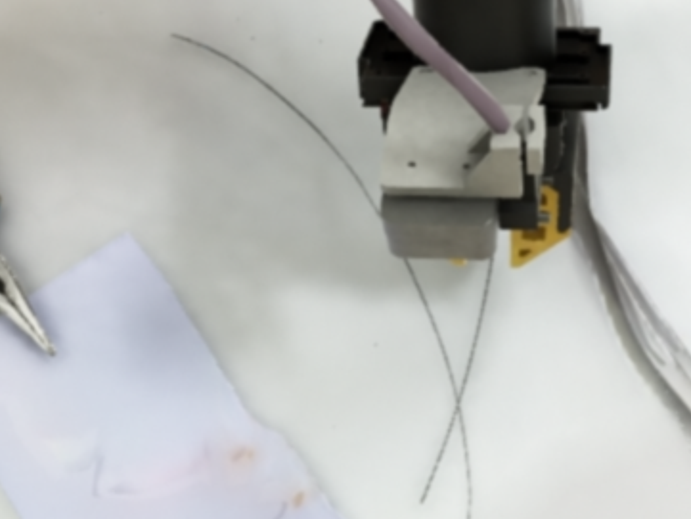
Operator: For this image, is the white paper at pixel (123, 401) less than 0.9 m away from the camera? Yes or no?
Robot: Yes
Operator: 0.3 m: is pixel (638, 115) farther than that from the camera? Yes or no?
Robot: Yes
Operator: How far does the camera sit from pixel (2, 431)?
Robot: 0.684 m
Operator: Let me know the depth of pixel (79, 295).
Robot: 0.702 m
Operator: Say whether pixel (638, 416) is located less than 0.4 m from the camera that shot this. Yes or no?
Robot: No
